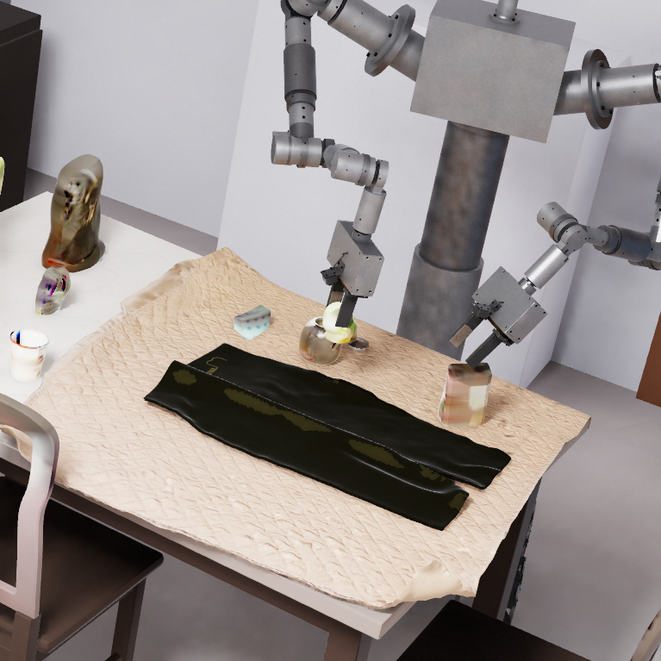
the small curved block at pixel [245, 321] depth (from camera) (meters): 3.92
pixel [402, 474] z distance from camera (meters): 3.54
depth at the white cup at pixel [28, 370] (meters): 3.60
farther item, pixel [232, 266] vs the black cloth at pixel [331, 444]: pixel [232, 266]
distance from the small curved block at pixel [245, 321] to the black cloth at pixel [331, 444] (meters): 0.45
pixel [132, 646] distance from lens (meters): 3.87
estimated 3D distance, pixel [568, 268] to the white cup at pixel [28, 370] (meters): 2.34
